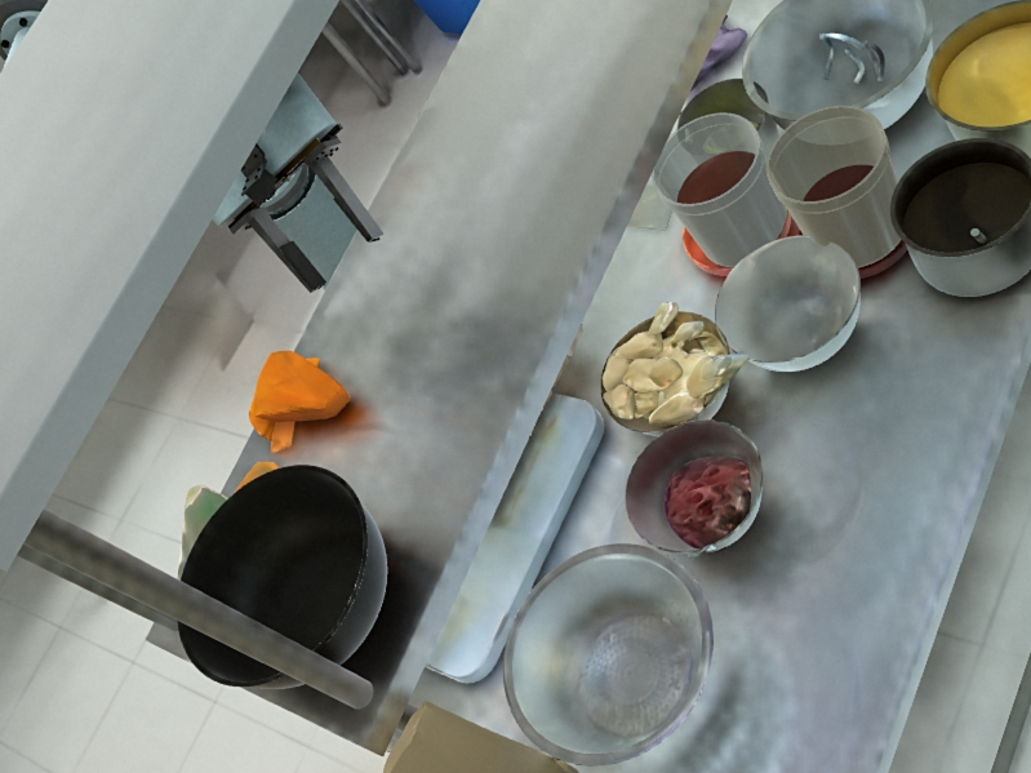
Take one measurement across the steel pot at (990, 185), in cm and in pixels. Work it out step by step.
Actual span ≈ 18.2 cm
Edges: (939, 147), (1009, 286)
Span in pixels = √((1009 − 939)² + (286 − 147)²) = 156 px
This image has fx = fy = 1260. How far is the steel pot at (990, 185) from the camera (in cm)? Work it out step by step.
Distance = focal length × actual span / span in pixels = 1260 × 18.2 / 156 = 147.0 cm
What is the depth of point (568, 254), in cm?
115.7
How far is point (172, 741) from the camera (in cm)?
289.1
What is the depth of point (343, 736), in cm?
103.7
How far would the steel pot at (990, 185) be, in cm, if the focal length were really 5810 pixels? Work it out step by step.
Distance = focal length × actual span / span in pixels = 5810 × 18.2 / 156 = 677.8 cm
